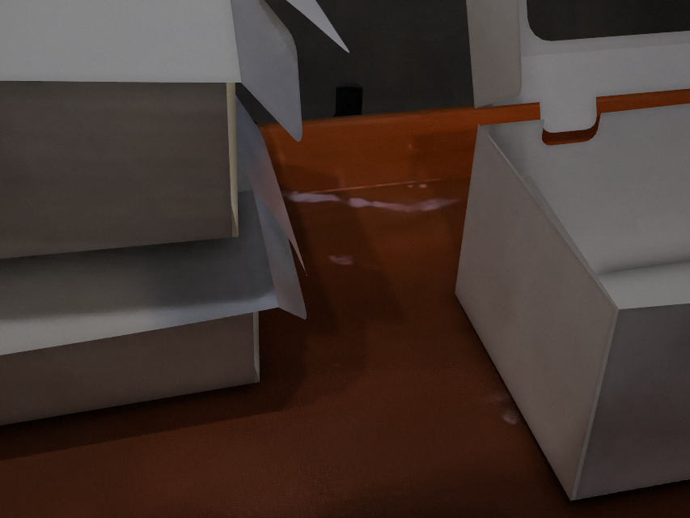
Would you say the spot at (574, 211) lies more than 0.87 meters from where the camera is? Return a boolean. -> false
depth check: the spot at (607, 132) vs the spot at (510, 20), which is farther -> spot at (607, 132)
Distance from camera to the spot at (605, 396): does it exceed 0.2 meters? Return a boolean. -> true
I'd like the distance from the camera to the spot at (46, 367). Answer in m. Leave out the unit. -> 0.355
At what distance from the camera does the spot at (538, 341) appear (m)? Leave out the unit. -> 0.356
